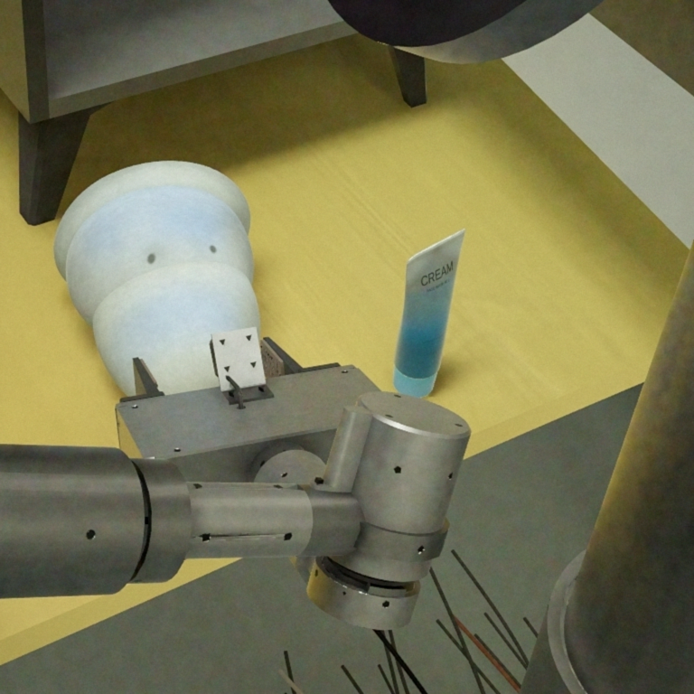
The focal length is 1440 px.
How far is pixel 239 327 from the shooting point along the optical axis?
3.140 ft

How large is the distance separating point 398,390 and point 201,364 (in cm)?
16.0

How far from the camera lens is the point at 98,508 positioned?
54.5cm

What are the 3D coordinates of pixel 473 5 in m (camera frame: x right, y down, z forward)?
(0.028, -0.075, 0.318)

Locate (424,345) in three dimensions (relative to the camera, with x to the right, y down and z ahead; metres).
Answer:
(0.053, -0.001, 0.992)

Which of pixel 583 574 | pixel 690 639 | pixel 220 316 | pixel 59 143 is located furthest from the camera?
pixel 59 143

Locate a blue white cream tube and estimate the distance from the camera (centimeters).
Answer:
(439, 265), 96.2 centimeters

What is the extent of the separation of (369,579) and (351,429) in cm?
7.2

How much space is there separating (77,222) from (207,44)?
0.187 m

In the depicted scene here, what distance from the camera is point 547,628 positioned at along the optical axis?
2.553ft

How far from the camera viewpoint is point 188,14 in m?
1.119

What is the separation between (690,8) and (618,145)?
0.590m

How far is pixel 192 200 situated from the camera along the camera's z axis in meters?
0.989

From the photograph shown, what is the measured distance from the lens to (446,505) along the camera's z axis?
0.649 meters

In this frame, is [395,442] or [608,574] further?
[608,574]

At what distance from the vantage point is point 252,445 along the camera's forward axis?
2.556ft

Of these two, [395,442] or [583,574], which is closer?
[395,442]

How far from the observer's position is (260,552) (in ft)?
2.005
